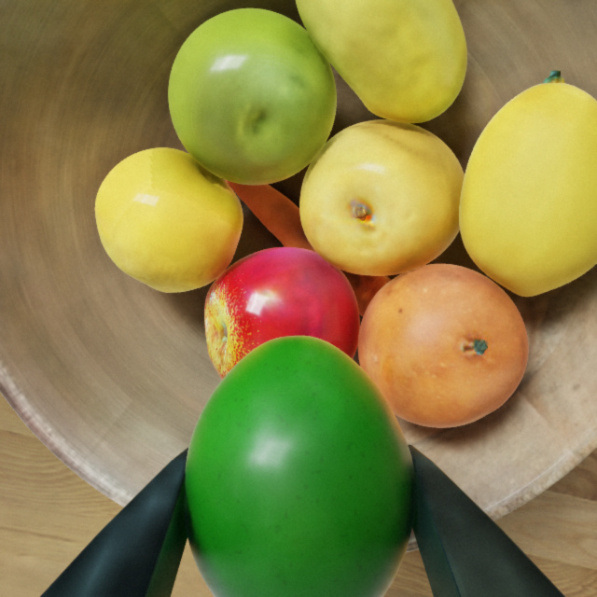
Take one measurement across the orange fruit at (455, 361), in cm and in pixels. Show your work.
Real size ≈ 7.3 cm
Opposite edges: (396, 276), (491, 412)
Apparent size = √((491 - 396)² + (412 - 276)²) = 166 px
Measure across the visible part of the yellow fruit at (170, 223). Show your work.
Real size ≈ 6.8 cm
Opposite edges: (107, 175), (227, 266)
Apparent size = √((227 - 107)² + (266 - 175)²) = 151 px
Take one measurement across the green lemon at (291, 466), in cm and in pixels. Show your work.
Real size ≈ 6.1 cm
Opposite edges: (185, 466), (413, 466)
Apparent size = 413 - 185 = 228 px
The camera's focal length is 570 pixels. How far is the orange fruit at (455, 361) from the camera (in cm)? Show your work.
Depth = focal length · real size / apparent size = 570 · 7.3 / 166 = 25.1 cm
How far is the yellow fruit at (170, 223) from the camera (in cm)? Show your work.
Depth = focal length · real size / apparent size = 570 · 6.8 / 151 = 25.7 cm
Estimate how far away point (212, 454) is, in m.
0.147
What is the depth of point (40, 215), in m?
0.272
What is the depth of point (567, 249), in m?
0.229
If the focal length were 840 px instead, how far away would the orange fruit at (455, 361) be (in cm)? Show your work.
Depth = focal length · real size / apparent size = 840 · 7.3 / 166 = 36.9 cm
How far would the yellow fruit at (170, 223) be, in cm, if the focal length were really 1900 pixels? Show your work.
Depth = focal length · real size / apparent size = 1900 · 6.8 / 151 = 85.6 cm
